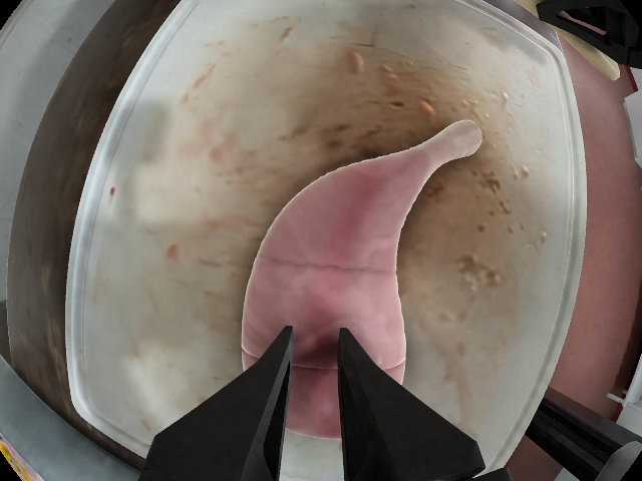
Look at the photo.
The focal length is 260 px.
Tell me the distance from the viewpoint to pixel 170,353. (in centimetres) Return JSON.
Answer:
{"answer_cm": 13.9}
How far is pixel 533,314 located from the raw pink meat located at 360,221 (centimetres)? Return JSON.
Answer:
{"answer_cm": 15.3}
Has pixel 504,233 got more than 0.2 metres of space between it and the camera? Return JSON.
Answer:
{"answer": false}
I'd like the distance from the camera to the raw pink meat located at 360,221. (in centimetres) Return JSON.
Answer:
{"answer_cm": 11.3}
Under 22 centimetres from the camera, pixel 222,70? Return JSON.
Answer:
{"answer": true}
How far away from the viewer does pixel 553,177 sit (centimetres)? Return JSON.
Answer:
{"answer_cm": 14.8}
